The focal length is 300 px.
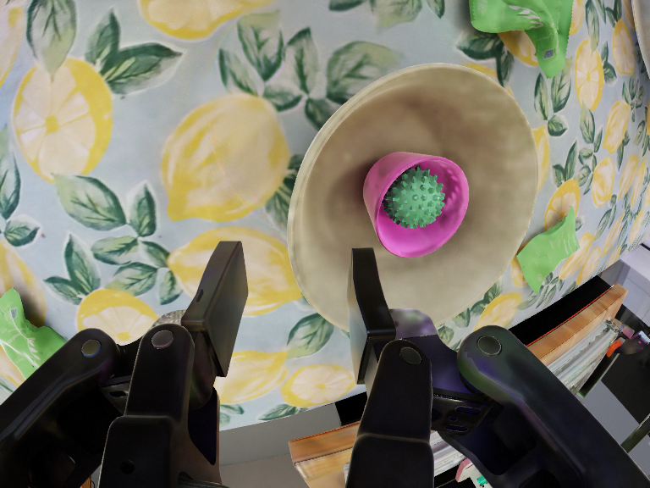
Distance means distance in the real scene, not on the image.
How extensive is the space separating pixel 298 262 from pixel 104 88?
0.462 feet

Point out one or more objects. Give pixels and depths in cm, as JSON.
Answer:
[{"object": "green spiky ball", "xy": [404, 202], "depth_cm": 15.4}, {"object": "green packet", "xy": [542, 245], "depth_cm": 26.1}]

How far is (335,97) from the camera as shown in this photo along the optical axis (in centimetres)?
15.7

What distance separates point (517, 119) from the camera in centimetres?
12.2

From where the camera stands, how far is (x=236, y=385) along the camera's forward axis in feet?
0.82

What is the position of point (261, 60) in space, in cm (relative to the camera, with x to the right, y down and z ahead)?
(-3.4, -9.6, 13.7)

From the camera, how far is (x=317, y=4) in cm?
12.8

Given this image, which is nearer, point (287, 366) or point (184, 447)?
point (184, 447)

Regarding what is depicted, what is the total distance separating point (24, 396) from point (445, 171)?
19.3 cm

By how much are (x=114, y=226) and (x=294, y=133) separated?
0.12m

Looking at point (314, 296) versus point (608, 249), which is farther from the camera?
point (608, 249)

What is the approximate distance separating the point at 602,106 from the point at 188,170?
16.10 inches

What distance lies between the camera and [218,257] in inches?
3.37

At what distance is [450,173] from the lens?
155 mm

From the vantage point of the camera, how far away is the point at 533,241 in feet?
0.86

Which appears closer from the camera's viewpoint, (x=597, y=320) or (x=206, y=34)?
(x=206, y=34)

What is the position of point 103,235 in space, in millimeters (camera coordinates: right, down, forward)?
(-139, -5, 155)

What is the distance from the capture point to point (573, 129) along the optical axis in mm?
217
